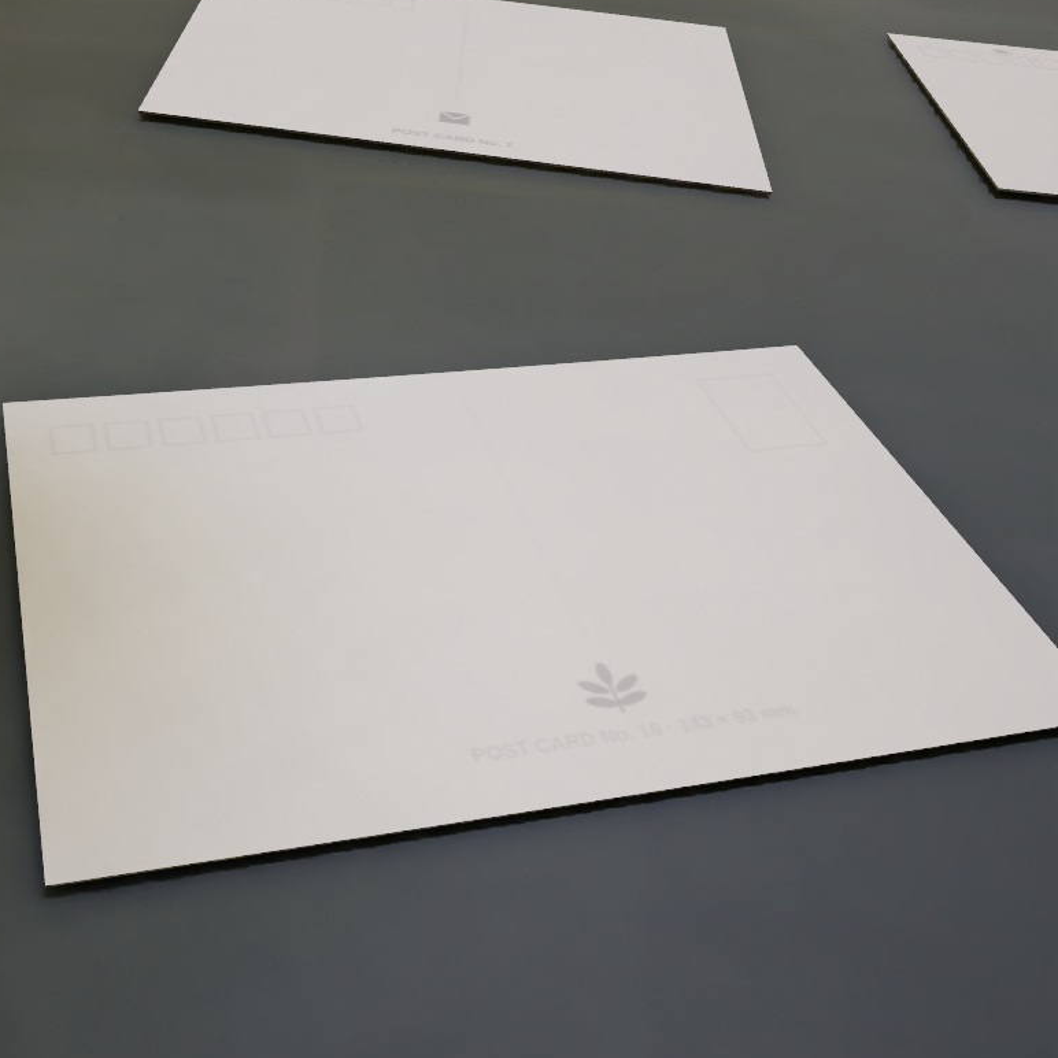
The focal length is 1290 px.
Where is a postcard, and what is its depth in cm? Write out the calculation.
Location: (352, 580)
Opposite edges: (24, 645), (982, 560)
Size in the image = √((982 − 24)² + (645 − 560)²) = 962 px
True size ≈ 14.3 cm
Depth = focal length × true size ÷ size in the image = 1290 × 14.3 ÷ 962 = 19.2 cm
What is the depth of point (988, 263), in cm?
27.4
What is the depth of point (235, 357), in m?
0.22
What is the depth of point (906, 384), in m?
0.24
